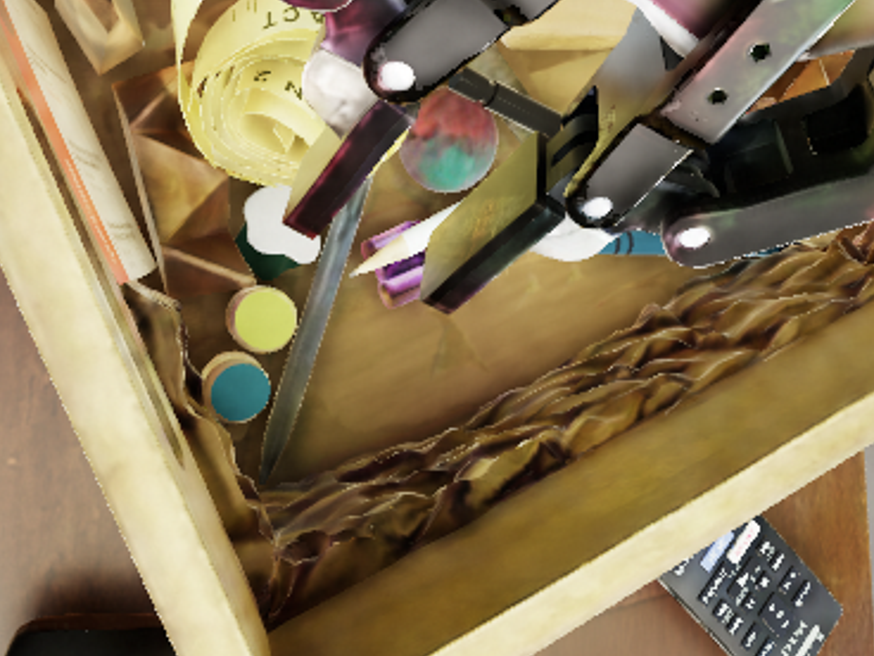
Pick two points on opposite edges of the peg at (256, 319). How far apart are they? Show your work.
Physical size ≈ 1.9 cm
Edges: (225, 319), (296, 319)
Apparent size = 296 − 225 = 71 px
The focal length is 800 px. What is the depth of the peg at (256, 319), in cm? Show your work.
Depth = focal length × physical size / apparent size = 800 × 1.9 / 71 = 21.4 cm
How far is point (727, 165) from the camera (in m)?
0.157
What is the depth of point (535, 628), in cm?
15.7
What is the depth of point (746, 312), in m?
0.261
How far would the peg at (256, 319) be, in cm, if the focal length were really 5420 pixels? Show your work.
Depth = focal length × physical size / apparent size = 5420 × 1.9 / 71 = 145.0 cm
